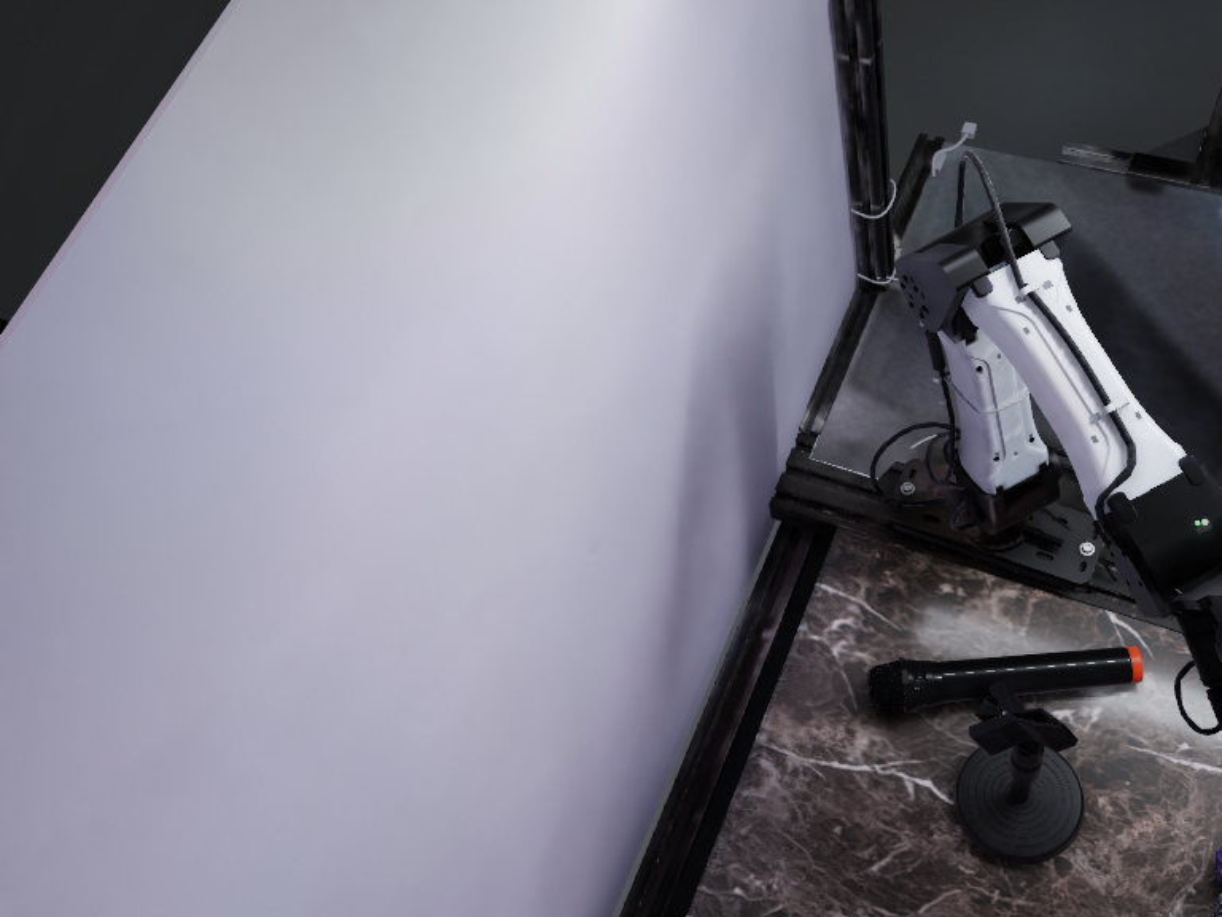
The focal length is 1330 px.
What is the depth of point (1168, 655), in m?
1.222
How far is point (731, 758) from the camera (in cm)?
131.9
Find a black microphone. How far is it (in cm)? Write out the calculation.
Position in the image: (1068, 671)
Opposite edges: (869, 687), (1143, 673)
Size in the image = √((1143 − 869)² + (687 − 673)²) = 274 px
Actual size ≈ 24.3 cm
Distance = focal length × actual size ÷ size in the image = 1330 × 24.3 ÷ 274 = 118.0 cm
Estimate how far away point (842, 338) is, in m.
1.451
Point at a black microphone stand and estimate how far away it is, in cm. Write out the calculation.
Position in the image: (1020, 825)
Opposite edges: (964, 761), (1083, 792)
Size in the image = √((1083 − 964)² + (792 − 761)²) = 123 px
Actual size ≈ 10.3 cm
Distance = focal length × actual size ÷ size in the image = 1330 × 10.3 ÷ 123 = 111.4 cm
